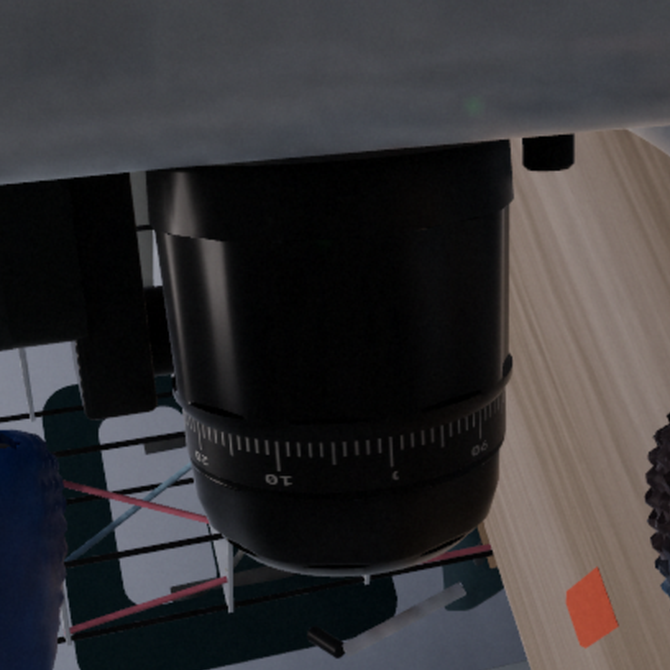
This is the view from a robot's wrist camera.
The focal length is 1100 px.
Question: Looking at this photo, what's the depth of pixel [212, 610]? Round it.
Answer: 1.06 m

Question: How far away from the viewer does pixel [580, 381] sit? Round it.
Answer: 0.36 m

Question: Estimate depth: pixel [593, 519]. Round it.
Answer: 0.36 m

